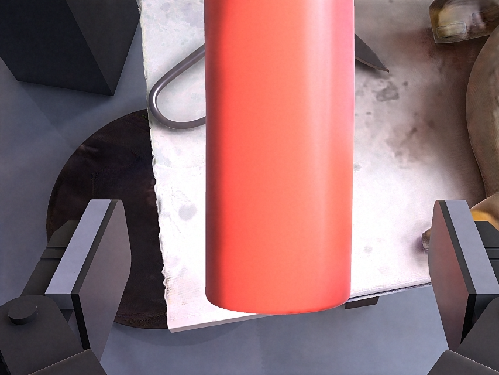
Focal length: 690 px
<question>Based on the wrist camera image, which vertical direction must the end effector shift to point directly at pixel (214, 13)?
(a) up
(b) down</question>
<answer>a</answer>
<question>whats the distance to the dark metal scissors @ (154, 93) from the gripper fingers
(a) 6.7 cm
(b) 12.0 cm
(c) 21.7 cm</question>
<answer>c</answer>
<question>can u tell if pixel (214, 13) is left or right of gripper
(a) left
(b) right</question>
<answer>a</answer>
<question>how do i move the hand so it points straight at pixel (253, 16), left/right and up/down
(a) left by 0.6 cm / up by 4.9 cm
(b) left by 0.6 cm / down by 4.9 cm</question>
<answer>a</answer>
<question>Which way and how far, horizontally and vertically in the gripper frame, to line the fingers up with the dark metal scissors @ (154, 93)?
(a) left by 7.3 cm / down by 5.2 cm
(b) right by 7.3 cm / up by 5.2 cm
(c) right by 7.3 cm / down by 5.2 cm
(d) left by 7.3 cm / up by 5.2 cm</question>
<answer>a</answer>
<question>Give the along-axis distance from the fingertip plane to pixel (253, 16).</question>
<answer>1.3 cm</answer>
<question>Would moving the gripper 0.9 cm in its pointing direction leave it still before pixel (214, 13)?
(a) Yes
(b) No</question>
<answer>a</answer>
